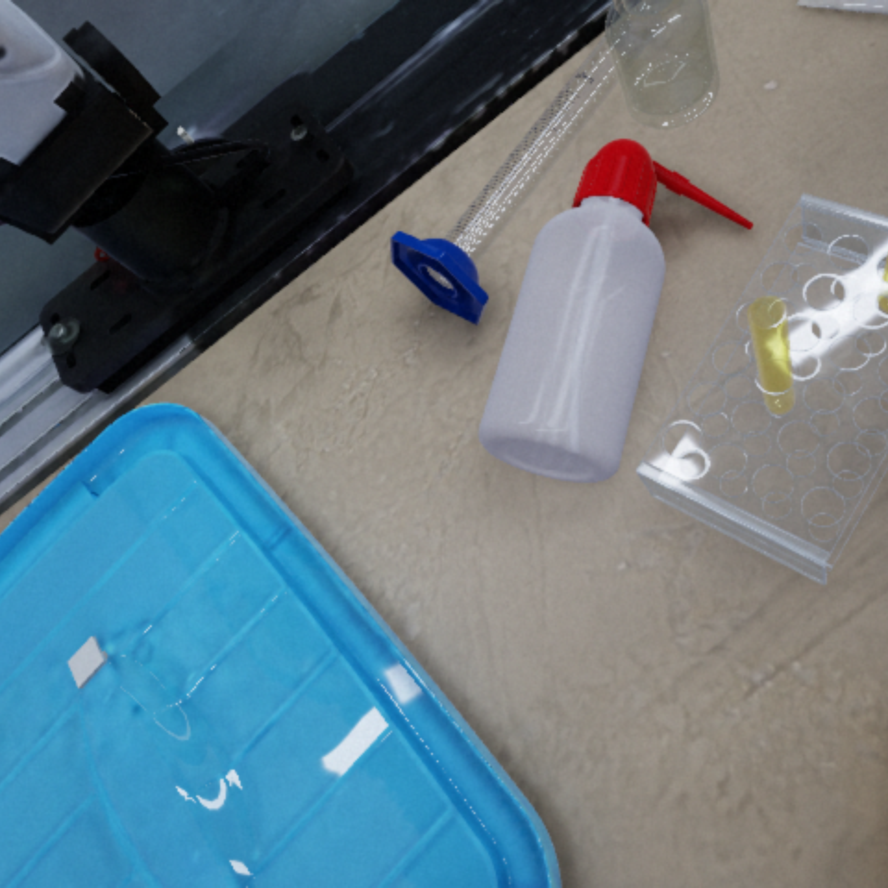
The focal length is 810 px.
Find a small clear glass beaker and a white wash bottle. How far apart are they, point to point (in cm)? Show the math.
Small clear glass beaker: pixel (644, 63), depth ≈ 35.7 cm
White wash bottle: pixel (579, 359), depth ≈ 30.4 cm
Difference in the image plane ≈ 14.0 cm
Depth difference = 35.7 - 30.4 = 5.3 cm
Total distance = √(difference in the image plane² + depth difference²) = √(14.0² + 5.3²) = 15.0 cm
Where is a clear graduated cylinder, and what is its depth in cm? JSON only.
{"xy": [454, 278], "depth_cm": 37.0}
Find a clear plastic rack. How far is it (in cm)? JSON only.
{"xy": [735, 402], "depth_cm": 29.9}
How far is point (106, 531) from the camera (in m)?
0.414
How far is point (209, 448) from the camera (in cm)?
42.1
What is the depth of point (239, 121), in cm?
50.1
